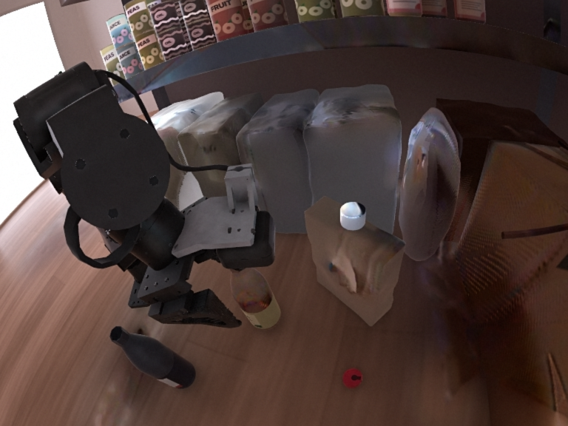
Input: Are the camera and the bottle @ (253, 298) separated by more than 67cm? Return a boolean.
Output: false
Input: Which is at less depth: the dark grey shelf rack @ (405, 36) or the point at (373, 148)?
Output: the dark grey shelf rack @ (405, 36)
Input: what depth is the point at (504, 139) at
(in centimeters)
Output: about 33.2cm
